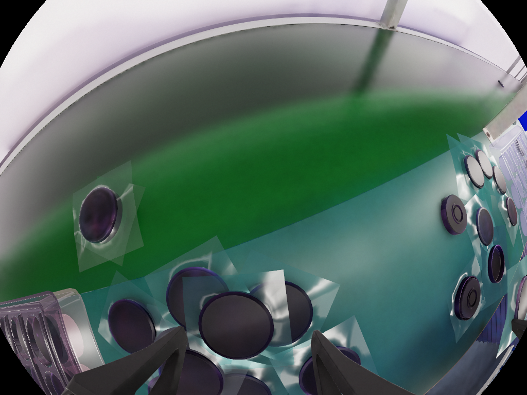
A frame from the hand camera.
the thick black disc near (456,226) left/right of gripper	right
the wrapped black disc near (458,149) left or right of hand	right
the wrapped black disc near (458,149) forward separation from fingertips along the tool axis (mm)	156
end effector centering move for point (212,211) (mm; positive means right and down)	-41, -50
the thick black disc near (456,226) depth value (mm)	175
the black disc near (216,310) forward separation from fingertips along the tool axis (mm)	41
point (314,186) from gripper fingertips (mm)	156
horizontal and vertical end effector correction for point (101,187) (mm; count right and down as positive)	-171, -79
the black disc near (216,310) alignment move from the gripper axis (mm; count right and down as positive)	-29, 16
